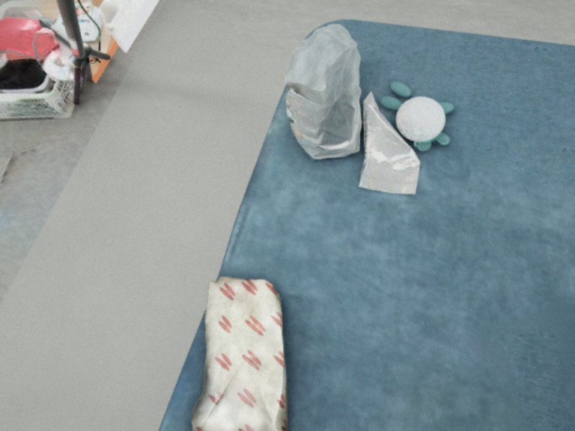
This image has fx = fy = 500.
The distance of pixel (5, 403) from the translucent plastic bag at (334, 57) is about 124.7 cm.
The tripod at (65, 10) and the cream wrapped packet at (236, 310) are 77.6 cm apart.
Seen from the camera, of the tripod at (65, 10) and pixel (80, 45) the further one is pixel (80, 45).
